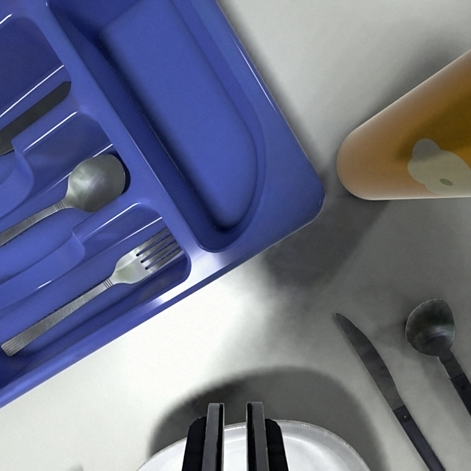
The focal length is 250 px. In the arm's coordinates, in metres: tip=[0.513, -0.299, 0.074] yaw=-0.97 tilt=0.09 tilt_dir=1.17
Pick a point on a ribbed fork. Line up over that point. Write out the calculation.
Ribbed fork: at (133, 264)
Going straight down, the gripper lands at: (241, 314)
Error right in the image ≈ -0.092 m
Error up in the image ≈ 0.043 m
Image right, in the arm's axes = (cos(yaw), sin(yaw)) = (cos(-0.97), sin(-0.97)) = (0.565, -0.825)
Image up, in the arm's axes = (-sin(yaw), cos(yaw)) = (0.825, 0.565)
Move = error right × image right + error up × image up = -0.092 × (0.565, -0.825) + 0.043 × (0.825, 0.565) = (-0.017, 0.100) m
Target = tip + move = (0.513, -0.299) + (-0.017, 0.100) = (0.496, -0.199) m
Distance to move = √((-0.017)² + 0.100²) = 0.101 m
Lined up before moving (within 0.02 m)? 0.101 ≥ 0.02, so no
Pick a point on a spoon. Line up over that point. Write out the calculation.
Spoon: at (102, 189)
Going straight down, the gripper lands at: (241, 314)
Error right in the image ≈ -0.115 m
Error up in the image ≈ 0.105 m
Image right, in the arm's axes = (cos(yaw), sin(yaw)) = (cos(-0.97), sin(-0.97)) = (0.565, -0.825)
Image up, in the arm's axes = (-sin(yaw), cos(yaw)) = (0.825, 0.565)
Move = error right × image right + error up × image up = -0.115 × (0.565, -0.825) + 0.105 × (0.825, 0.565) = (0.022, 0.154) m
Target = tip + move = (0.513, -0.299) + (0.022, 0.154) = (0.535, -0.145) m
Distance to move = √(0.022² + 0.154²) = 0.156 m
Lined up before moving (within 0.02 m)? 0.156 ≥ 0.02, so no
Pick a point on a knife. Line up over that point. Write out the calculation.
Knife: at (432, 463)
Going straight down, the gripper lands at: (241, 314)
Error right in the image ≈ 0.168 m
Error up in the image ≈ -0.131 m
Image right, in the arm's axes = (cos(yaw), sin(yaw)) = (cos(-0.97), sin(-0.97)) = (0.565, -0.825)
Image up, in the arm's axes = (-sin(yaw), cos(yaw)) = (0.825, 0.565)
Move = error right × image right + error up × image up = 0.168 × (0.565, -0.825) + (-0.131) × (0.825, 0.565) = (-0.013, -0.213) m
Target = tip + move = (0.513, -0.299) + (-0.013, -0.213) = (0.500, -0.512) m
Distance to move = √((-0.013)² + (-0.213)²) = 0.213 m
Lined up before moving (within 0.02 m)? 0.213 ≥ 0.02, so no
